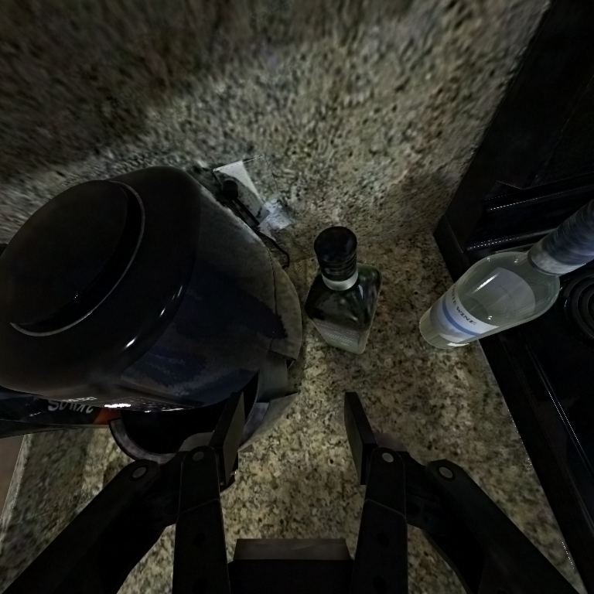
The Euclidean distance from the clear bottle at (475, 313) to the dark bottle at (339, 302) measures 14.8 cm.
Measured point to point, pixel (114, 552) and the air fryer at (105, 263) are 16.1 cm apart.
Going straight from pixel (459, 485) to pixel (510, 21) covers 35.6 cm.
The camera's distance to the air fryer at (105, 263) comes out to 16.4 cm.
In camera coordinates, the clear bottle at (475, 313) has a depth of 23.7 cm.
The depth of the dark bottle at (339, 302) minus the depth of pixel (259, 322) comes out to -4.6 cm.
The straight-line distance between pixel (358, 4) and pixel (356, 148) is 12.1 cm.
